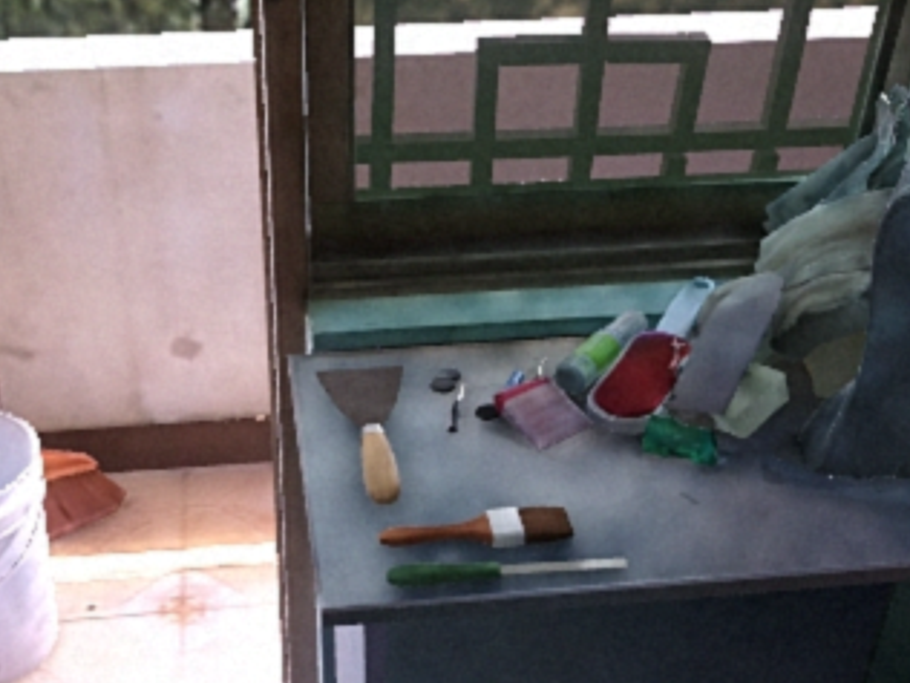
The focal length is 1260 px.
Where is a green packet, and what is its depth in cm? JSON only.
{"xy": [658, 433], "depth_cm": 99.0}
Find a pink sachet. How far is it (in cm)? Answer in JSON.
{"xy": [548, 425], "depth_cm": 101.8}
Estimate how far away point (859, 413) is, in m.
0.929
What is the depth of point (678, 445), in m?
0.980
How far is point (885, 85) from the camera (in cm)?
117.0
